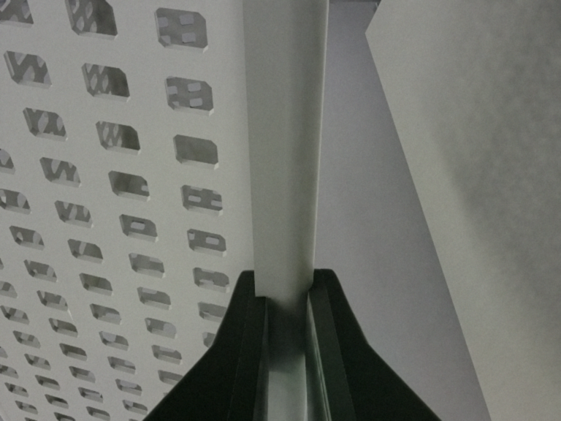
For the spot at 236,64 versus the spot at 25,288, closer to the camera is the spot at 236,64.
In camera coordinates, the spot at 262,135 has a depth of 7.8 cm.
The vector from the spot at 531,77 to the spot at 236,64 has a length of 35.8 cm.
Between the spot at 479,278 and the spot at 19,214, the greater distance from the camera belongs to the spot at 479,278.
